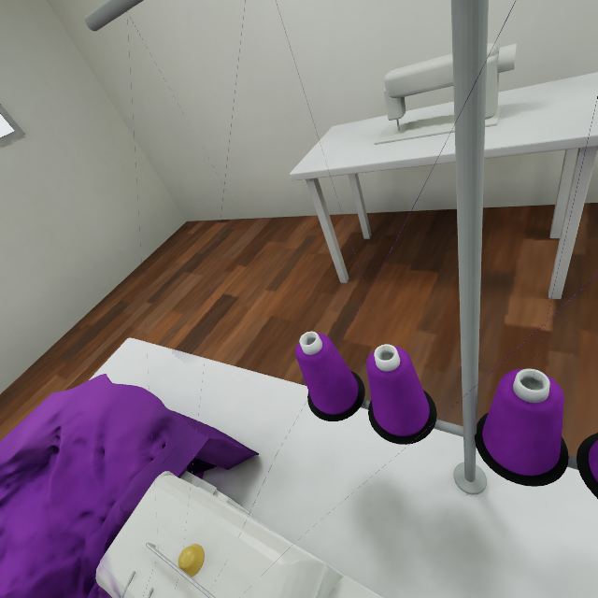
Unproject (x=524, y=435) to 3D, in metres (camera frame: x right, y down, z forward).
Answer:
(0.203, 0.123, 0.300)

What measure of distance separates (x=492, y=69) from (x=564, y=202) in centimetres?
80.6

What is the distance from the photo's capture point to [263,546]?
1.035 feet

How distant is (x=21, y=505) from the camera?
23.04 inches

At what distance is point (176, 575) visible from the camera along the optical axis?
1.051 feet

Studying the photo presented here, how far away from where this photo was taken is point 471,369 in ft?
0.98

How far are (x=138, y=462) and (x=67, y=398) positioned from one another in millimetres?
270

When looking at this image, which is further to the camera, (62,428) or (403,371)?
(62,428)

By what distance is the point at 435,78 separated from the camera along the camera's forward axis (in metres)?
1.26

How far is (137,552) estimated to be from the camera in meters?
0.35

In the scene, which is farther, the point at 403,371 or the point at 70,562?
the point at 70,562

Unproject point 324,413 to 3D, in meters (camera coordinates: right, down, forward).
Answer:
(0.036, 0.160, 0.467)

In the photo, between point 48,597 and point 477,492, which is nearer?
point 477,492

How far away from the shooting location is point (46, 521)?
0.56m

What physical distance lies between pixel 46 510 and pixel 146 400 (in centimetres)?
22.3

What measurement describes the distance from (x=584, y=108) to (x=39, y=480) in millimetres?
1815

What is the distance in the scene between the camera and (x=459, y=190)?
7.53 inches
